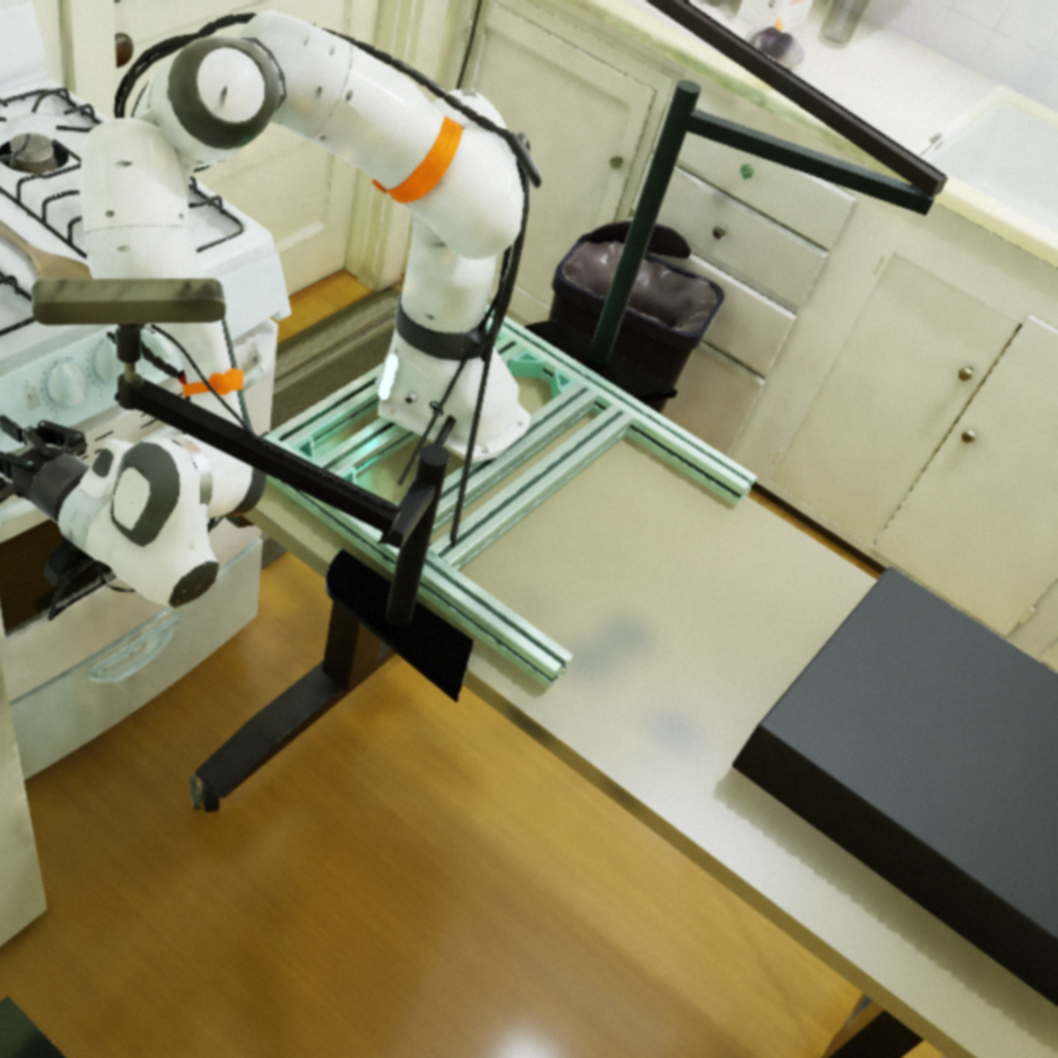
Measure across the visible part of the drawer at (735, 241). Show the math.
Physical span ≈ 13.1 cm
Edge pixels: (723, 262), (753, 211)
Apparent span = √((753 - 723)² + (262 - 211)²) = 59 px
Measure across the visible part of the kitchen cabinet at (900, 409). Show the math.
Physical span ≈ 28.4 cm
Edge pixels: (829, 369), (946, 435)
Apparent span = √((946 - 829)² + (435 - 369)²) = 134 px
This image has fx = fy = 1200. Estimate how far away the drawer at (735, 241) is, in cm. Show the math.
Depth = focal length · physical span / apparent span = 1200 · 13.1 / 59 = 266.4 cm
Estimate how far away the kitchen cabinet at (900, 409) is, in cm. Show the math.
Depth = focal length · physical span / apparent span = 1200 · 28.4 / 134 = 254.3 cm
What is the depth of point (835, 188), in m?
2.411
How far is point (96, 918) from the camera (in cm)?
197.7
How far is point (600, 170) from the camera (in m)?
2.740
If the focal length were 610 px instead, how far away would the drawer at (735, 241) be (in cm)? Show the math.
Depth = focal length · physical span / apparent span = 610 · 13.1 / 59 = 135.4 cm
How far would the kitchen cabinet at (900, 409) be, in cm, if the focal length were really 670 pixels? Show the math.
Depth = focal length · physical span / apparent span = 670 · 28.4 / 134 = 142.0 cm
